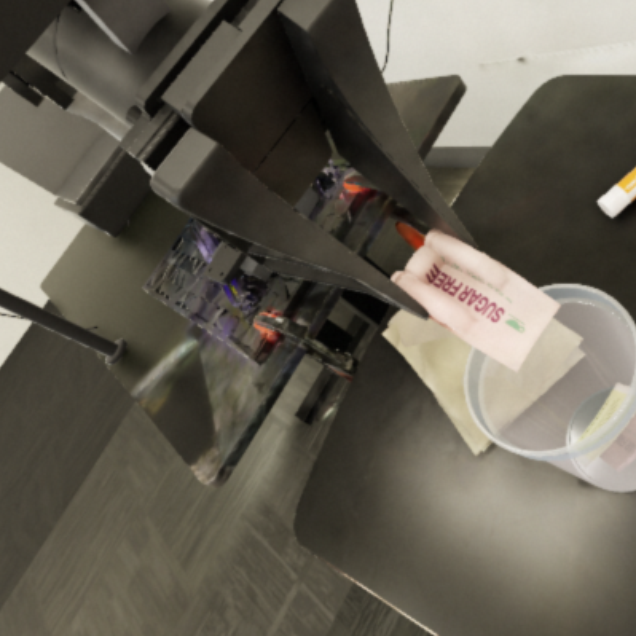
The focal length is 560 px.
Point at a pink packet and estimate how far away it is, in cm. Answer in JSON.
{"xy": [455, 273], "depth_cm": 24.1}
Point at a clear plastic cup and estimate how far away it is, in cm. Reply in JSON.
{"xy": [552, 391], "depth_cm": 35.4}
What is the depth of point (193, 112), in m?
0.156
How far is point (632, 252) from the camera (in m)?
0.413
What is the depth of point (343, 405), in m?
0.514
